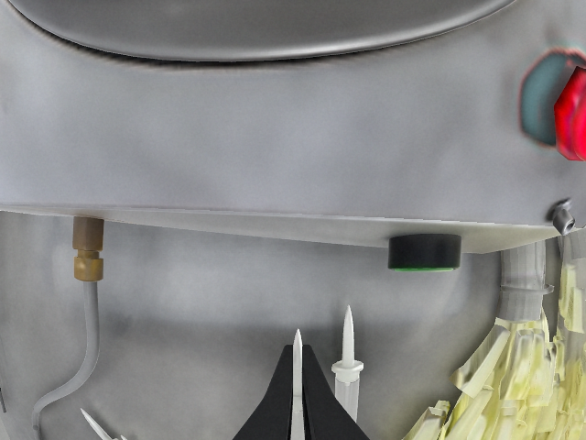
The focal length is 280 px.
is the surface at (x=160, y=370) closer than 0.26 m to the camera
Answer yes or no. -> yes
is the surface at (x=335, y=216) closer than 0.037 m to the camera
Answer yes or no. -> no
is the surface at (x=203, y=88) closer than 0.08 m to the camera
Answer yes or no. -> yes
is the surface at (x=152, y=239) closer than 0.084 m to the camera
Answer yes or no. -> no
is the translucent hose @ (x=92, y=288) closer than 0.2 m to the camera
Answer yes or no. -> yes
